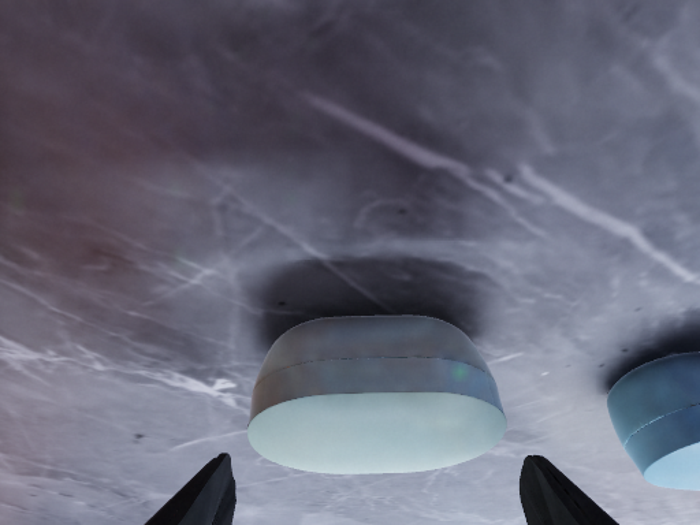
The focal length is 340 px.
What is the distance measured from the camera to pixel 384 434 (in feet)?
0.234

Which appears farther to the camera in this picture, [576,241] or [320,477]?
[320,477]

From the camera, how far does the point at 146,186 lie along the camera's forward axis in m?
0.066

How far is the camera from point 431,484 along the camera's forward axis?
169mm

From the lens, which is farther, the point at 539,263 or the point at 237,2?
the point at 539,263

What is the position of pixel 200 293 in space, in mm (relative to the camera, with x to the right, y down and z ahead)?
(-36, 7, 84)

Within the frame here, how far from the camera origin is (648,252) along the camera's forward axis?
78 millimetres

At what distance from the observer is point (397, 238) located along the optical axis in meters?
0.074

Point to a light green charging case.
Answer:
[353,364]

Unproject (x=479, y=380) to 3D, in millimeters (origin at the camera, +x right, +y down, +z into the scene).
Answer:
(27, 25, 73)

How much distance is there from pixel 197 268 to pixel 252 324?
2.2 centimetres

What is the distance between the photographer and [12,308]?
0.283 ft

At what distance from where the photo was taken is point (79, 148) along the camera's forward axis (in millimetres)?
61

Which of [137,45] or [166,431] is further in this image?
[166,431]

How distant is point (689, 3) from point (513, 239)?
0.141 ft

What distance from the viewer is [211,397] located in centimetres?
11.4

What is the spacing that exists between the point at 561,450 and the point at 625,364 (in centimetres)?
6.3

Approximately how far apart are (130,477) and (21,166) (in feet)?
0.514
